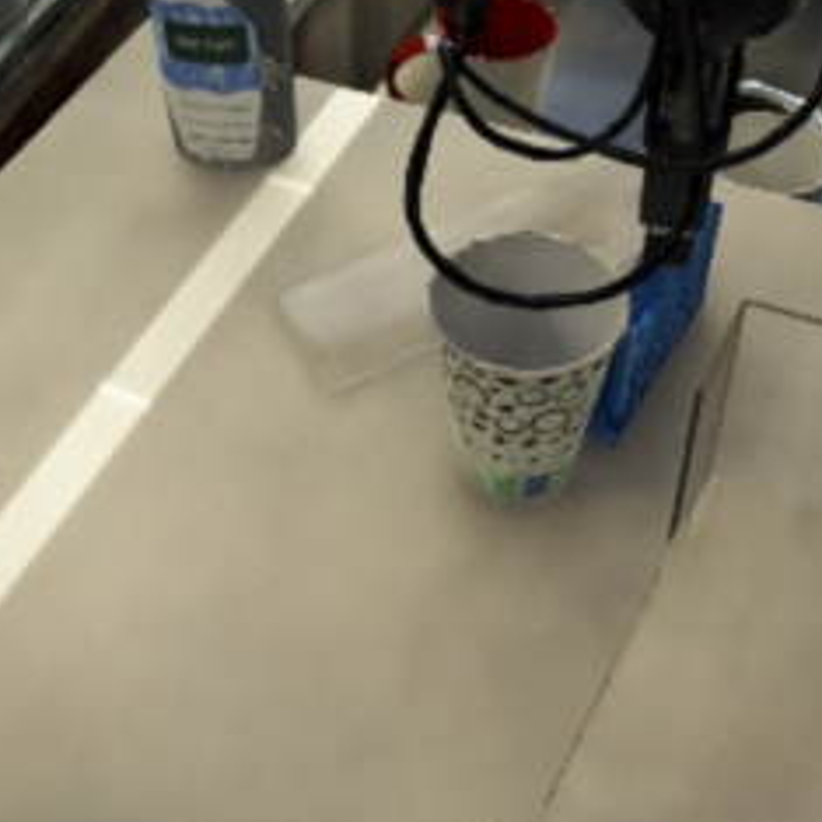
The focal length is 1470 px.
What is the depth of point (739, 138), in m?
0.98
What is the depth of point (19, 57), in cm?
119.0
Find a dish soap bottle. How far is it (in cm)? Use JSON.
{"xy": [239, 71], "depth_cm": 84.3}
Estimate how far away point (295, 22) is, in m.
1.04
